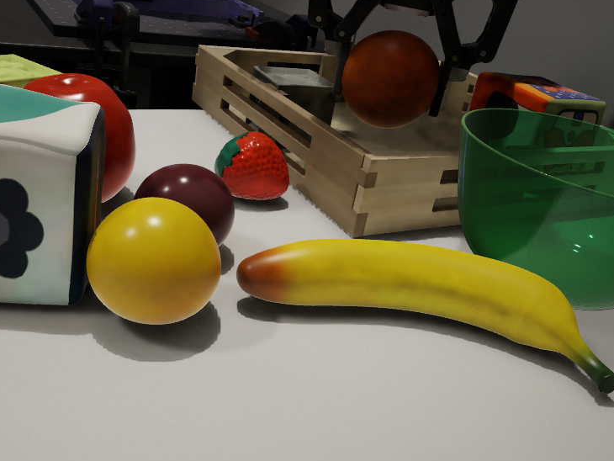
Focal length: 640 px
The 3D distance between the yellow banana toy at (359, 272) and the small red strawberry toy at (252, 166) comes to thirteen centimetres.
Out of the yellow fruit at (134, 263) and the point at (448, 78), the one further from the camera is the point at (448, 78).
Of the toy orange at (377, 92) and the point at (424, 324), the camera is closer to the point at (424, 324).
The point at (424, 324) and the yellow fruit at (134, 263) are fifteen centimetres apart.
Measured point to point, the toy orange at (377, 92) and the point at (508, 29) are one hundred twenty-six centimetres apart.
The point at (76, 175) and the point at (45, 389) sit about eight centimetres from each other.
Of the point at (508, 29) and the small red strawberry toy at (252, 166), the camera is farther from the point at (508, 29).
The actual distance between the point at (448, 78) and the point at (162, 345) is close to twenty-nine centimetres.
